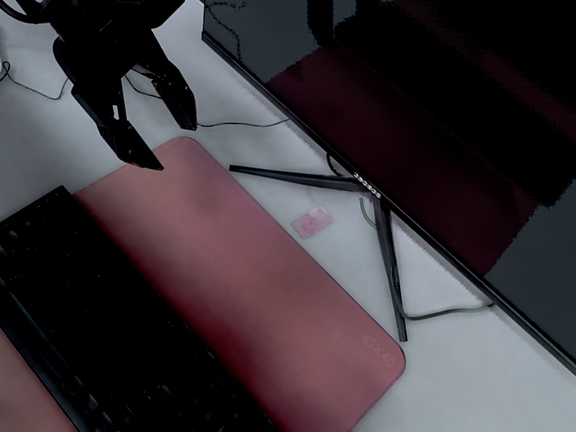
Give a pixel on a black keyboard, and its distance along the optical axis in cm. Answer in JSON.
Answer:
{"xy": [127, 338], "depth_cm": 52.5}

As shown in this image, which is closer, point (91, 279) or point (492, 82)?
point (492, 82)

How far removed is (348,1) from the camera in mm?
467

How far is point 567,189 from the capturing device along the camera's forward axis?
0.420 meters

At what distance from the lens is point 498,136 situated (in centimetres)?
43.8

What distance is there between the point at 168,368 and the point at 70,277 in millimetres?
152

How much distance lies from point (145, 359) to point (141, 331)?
30 millimetres

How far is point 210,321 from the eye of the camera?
574mm

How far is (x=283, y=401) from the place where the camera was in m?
0.546

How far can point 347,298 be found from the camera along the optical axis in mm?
632

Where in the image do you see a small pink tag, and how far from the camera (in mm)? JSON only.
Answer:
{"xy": [314, 222], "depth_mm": 682}

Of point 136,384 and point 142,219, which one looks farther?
point 142,219

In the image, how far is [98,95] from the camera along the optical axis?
0.470m

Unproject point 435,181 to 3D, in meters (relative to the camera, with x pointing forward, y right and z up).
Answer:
(0.521, 0.155, 0.037)

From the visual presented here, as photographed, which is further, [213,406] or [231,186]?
[231,186]

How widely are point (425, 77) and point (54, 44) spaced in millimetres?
348

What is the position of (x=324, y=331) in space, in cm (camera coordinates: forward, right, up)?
(60.1, 4.4, -14.1)

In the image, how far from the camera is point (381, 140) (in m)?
0.544

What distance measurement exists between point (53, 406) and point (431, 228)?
45.0 cm
